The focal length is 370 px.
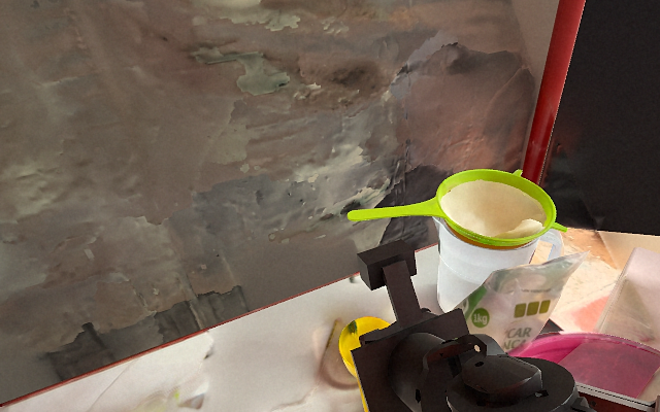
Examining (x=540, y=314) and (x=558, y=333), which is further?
(x=558, y=333)

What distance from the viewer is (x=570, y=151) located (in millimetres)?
1810

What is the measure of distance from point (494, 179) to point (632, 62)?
1.545 meters

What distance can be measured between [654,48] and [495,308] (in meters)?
1.779

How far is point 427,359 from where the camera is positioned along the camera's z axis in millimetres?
238

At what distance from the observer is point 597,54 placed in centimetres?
156.2

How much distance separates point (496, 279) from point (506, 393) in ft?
0.685

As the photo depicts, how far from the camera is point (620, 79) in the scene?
5.231 feet

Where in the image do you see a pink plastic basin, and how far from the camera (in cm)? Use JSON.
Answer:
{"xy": [548, 343], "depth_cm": 42.0}

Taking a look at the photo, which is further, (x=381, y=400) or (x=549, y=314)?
(x=549, y=314)

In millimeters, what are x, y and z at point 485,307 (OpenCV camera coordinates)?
(152, 100, 366)

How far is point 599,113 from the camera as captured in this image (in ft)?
5.533

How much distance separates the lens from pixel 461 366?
243 millimetres

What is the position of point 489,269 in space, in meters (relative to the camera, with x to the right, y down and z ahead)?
(0.201, 0.080, 0.470)

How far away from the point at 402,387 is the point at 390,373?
0.080 ft

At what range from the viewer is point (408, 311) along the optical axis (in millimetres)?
293

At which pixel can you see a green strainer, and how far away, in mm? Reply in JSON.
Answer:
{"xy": [499, 217], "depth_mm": 531}

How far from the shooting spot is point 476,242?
1.490 feet

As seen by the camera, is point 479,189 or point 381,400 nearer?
point 381,400
